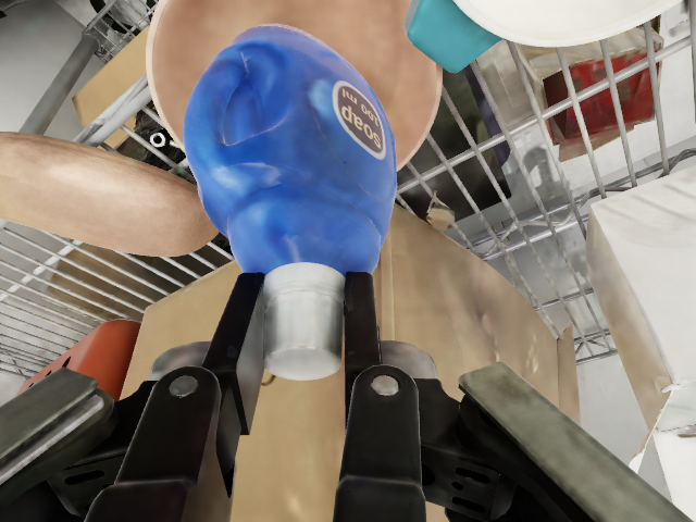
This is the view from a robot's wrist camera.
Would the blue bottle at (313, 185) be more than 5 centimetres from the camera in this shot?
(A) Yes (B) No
(A) Yes
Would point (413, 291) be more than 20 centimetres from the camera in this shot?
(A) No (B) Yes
(B) Yes
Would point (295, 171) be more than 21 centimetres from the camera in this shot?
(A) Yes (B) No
(B) No
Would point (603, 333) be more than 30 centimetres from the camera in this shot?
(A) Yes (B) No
(A) Yes
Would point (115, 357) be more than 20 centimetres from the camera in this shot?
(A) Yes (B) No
(A) Yes
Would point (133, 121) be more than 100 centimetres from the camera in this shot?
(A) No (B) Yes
(A) No
